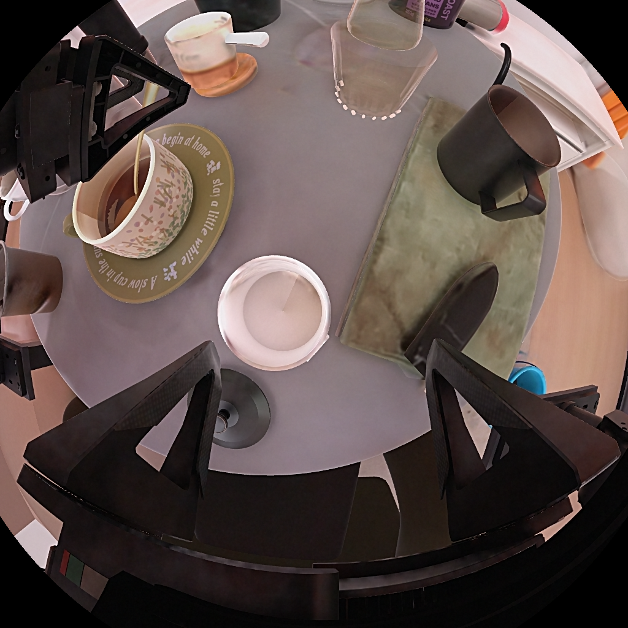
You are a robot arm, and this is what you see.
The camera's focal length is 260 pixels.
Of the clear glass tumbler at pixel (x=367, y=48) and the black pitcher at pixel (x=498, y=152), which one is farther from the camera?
clear glass tumbler
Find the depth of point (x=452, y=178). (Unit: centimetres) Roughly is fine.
17
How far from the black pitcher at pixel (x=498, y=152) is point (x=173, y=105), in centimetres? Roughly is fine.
21
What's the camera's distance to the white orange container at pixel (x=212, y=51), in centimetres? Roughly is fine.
13
